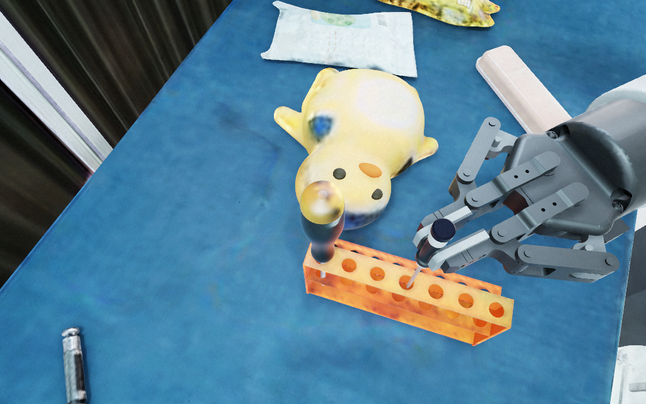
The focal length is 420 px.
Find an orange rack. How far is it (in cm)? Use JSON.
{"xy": [465, 303], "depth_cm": 37.9}
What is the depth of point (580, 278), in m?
0.264
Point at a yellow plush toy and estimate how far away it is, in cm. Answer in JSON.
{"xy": [366, 131], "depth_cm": 42.5}
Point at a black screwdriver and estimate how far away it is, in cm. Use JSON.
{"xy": [318, 209], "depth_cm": 25.3}
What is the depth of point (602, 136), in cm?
26.4
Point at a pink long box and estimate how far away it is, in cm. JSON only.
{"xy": [535, 110], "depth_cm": 51.0}
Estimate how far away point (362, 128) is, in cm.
42.6
